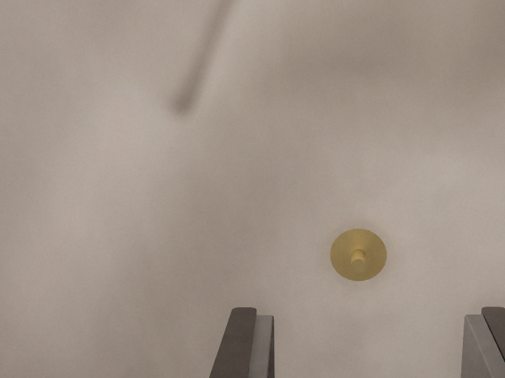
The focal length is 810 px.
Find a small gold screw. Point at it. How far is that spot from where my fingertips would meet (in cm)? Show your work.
Where the fingertips would meet: pixel (368, 356), depth ≈ 14.4 cm
Small gold screw: pixel (370, 258), depth ≈ 17.0 cm
Forward = object depth - fingertip depth = 17.0 - 14.4 = 2.6 cm
Right of the fingertips ≈ 0.2 cm
Down from the fingertips ≈ -1.5 cm
Distance = sqrt(forward^2 + right^2 + down^2) = sqrt(2.6^2 + 0.2^2 + (-1.5)^2) = 3.0 cm
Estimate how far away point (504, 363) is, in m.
0.125
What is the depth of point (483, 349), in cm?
12.9
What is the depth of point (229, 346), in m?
0.129
